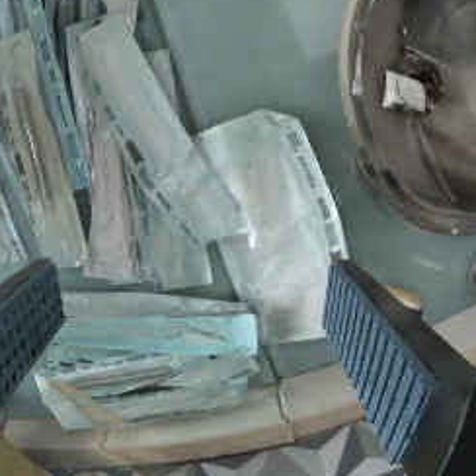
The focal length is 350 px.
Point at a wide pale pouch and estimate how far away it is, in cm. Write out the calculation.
Location: (299, 201)
Edges: (218, 248), (336, 208)
Size in the image = √((336 − 218)² + (248 − 208)²) = 125 px
Physical size ≈ 9.6 cm
Distance = focal length × physical size ÷ size in the image = 350 × 9.6 ÷ 125 = 26.9 cm
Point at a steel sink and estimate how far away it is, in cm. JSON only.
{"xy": [447, 178], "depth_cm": 33.7}
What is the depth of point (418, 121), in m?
0.356
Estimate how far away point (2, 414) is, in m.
0.319
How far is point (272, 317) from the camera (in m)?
0.281
